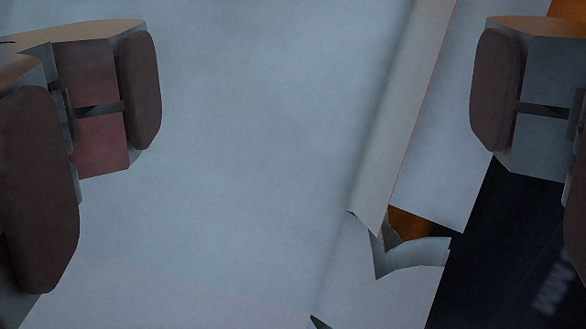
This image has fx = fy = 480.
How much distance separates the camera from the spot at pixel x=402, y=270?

Estimated at 8.1 inches.

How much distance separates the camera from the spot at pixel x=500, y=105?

Estimated at 4.6 inches.

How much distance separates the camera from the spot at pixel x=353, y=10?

Estimated at 8.5 inches.

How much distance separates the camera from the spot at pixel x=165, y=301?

Estimated at 9.2 inches.

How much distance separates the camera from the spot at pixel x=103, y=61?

Estimated at 4.4 inches.

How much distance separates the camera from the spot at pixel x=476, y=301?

Estimated at 8.0 inches.

